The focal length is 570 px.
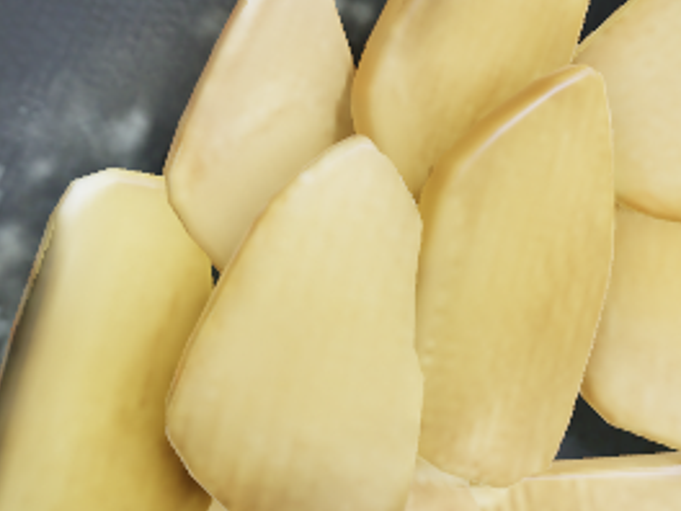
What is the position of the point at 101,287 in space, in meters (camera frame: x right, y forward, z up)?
(-0.031, 0.073, -0.003)

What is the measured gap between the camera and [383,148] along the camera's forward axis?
0.255 feet

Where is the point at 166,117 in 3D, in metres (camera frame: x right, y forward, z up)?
(-0.026, 0.079, 0.021)

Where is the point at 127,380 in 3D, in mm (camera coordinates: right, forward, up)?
(-29, 76, -15)

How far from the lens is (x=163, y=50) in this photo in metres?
0.07

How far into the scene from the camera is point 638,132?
90mm

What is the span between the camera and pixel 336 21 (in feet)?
0.25

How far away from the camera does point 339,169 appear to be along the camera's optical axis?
76mm

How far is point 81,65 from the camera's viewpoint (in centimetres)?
7.0

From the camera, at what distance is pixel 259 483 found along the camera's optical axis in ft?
0.26

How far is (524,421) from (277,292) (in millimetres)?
42

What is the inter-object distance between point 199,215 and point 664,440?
0.07m

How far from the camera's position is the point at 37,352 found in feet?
0.23

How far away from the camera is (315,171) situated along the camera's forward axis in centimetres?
7.6
